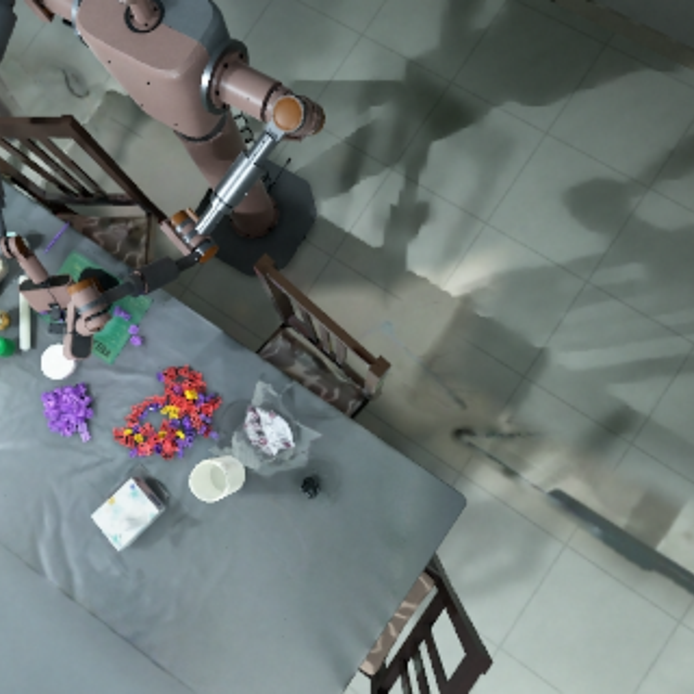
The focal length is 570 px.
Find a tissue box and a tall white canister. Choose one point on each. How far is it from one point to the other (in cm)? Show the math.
Tissue box: at (133, 504), depth ≈ 149.9 cm
Tall white canister: at (215, 476), depth ≈ 153.4 cm
Offset in the image plane ≈ 22.4 cm
Depth offset = 153.4 - 149.9 = 3.5 cm
Distance = √(offset in the image plane² + depth offset²) = √(22.4² + 3.5²) = 22.7 cm
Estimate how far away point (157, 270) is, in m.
1.244
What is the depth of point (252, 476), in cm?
152.4
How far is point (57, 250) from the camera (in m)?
1.689
